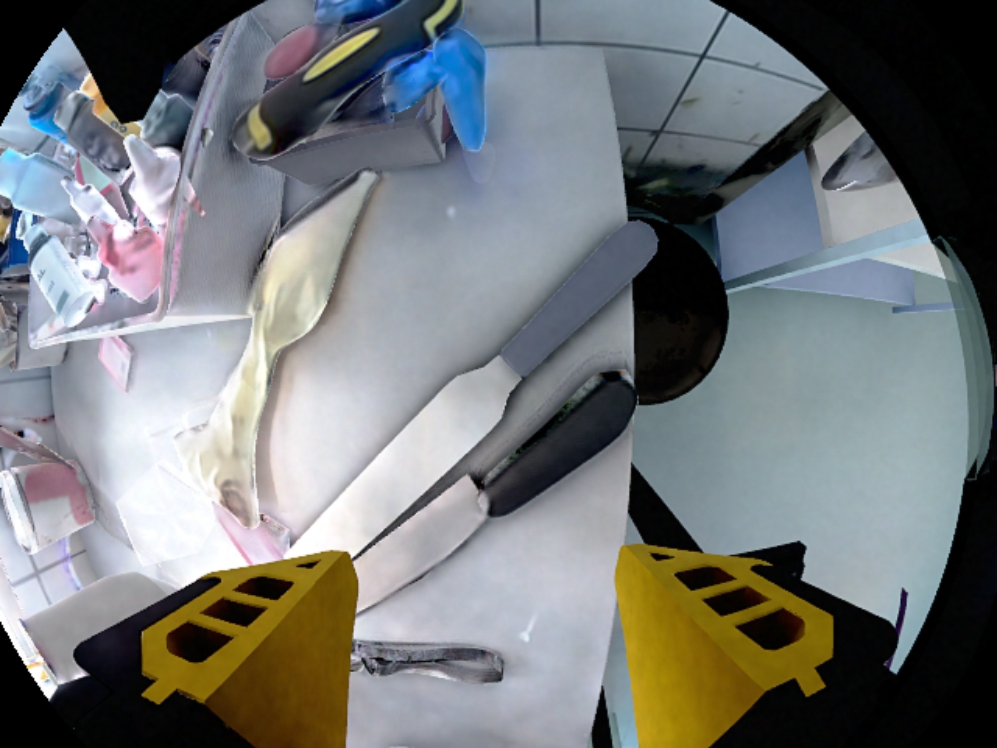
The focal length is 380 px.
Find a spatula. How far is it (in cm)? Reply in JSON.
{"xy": [605, 418], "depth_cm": 21.7}
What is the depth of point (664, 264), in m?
0.504
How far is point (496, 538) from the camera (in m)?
0.247
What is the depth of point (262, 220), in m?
0.219
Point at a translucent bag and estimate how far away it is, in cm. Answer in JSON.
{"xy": [156, 519], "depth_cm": 20.7}
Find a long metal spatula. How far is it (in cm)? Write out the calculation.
Pixel: (479, 405)
Opposite edges: (453, 378), (496, 422)
Span in pixels = sqrt((496 - 453)**2 + (422 - 378)**2) = 62 px
Real span ~ 3.7 cm
Distance = focal length * real span / span in pixels = 380 * 3.7 / 62 = 22.7 cm
